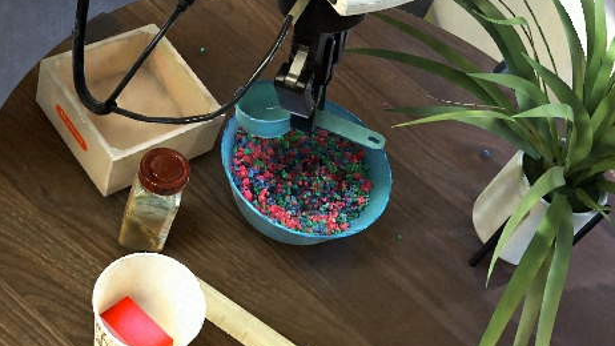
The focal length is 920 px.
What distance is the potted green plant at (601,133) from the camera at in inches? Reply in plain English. It's roughly 33.2 inches from the lens.
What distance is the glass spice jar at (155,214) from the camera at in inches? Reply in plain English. It's roughly 31.8 inches from the lens.
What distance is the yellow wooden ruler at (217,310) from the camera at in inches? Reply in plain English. It's roughly 33.0 inches from the lens.
